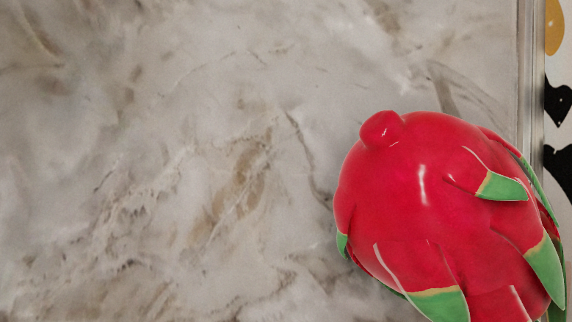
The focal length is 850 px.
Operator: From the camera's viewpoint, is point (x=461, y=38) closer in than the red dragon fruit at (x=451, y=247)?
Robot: no
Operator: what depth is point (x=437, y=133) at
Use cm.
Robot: 38.3 cm.
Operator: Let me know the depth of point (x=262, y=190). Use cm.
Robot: Close to 42.4 cm.
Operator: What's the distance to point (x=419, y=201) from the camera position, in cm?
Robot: It's about 37.5 cm away.
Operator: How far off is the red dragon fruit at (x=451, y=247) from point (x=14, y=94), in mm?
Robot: Best guess: 202 mm.
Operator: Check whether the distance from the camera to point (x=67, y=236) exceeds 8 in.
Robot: yes
